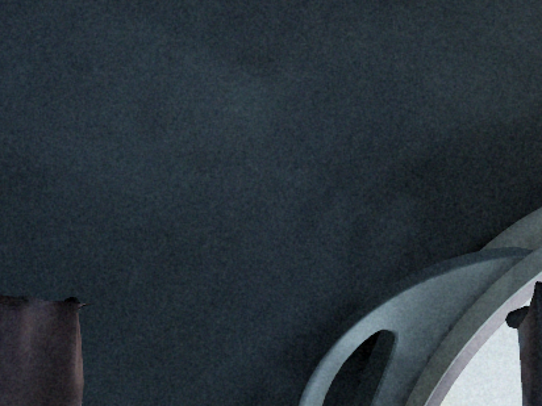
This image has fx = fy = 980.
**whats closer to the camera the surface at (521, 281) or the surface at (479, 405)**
The closer one is the surface at (521, 281).

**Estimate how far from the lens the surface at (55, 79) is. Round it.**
Maybe 20 centimeters.

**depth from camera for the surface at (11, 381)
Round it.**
Roughly 8 centimeters from the viewpoint.

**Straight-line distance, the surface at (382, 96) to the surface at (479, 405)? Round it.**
Around 7 centimeters, point to point.

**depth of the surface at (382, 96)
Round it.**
Approximately 19 centimeters.

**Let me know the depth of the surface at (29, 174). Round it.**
Depth: 20 centimeters.

